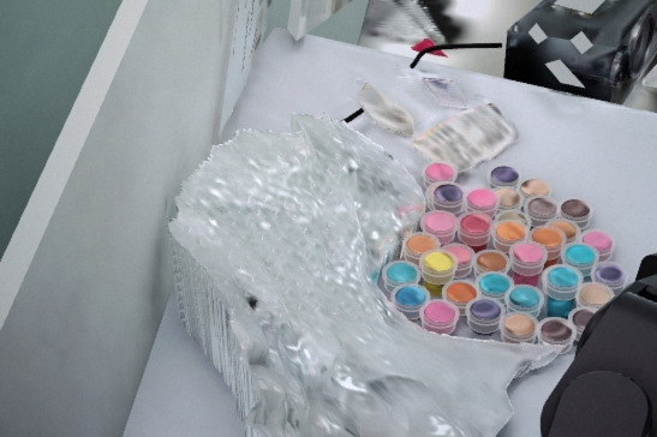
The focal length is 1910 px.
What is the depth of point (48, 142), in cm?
192.7
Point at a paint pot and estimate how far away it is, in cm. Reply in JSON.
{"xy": [561, 334], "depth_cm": 119.6}
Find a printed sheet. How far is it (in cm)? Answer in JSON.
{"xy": [240, 52], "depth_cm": 138.7}
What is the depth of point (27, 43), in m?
1.829
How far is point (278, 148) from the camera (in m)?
1.243
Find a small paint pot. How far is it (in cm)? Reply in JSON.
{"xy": [519, 231], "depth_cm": 126.2}
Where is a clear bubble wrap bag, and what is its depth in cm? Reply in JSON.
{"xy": [299, 275], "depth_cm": 117.9}
